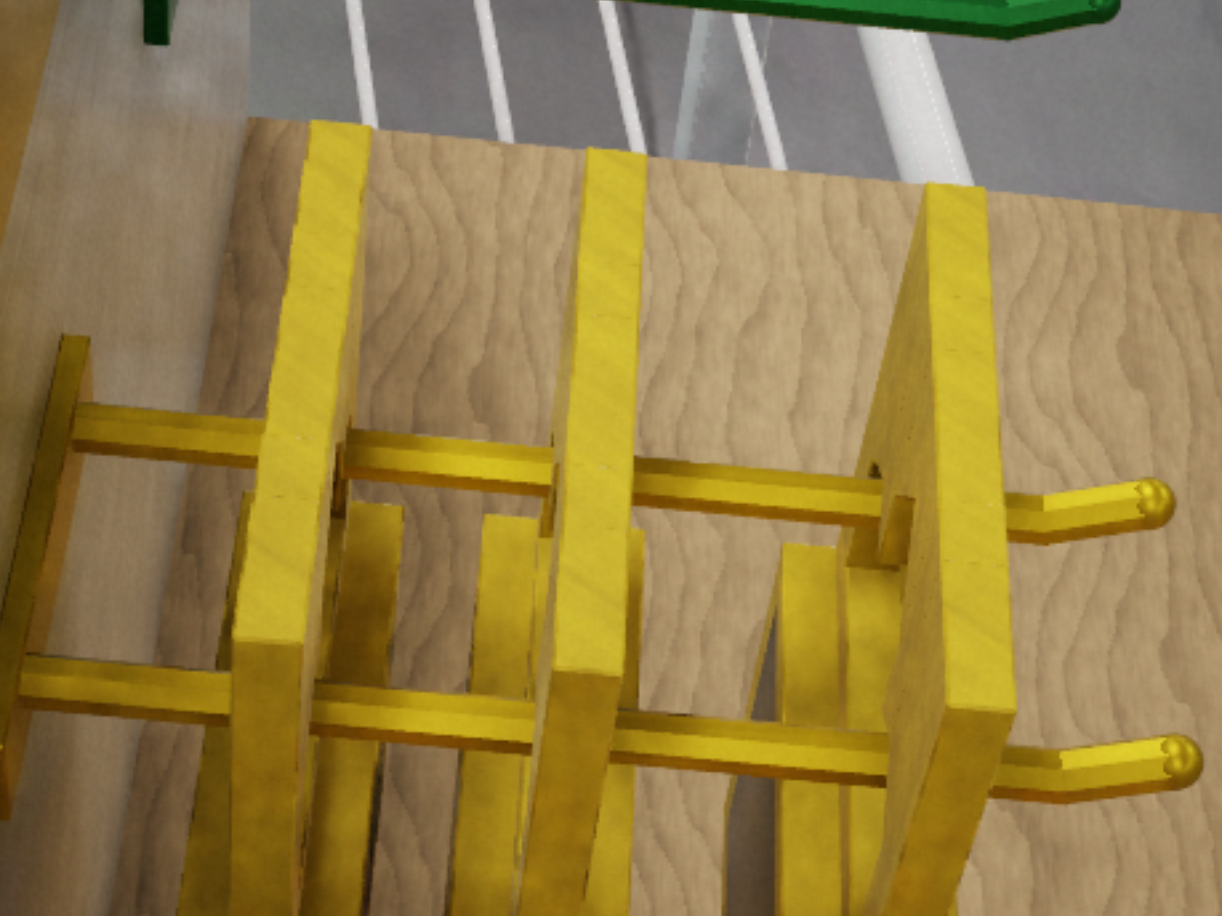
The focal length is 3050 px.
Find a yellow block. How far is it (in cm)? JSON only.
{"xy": [544, 912], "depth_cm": 28.2}
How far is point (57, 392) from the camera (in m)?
0.305
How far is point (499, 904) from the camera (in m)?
0.304
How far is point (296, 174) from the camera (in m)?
0.512
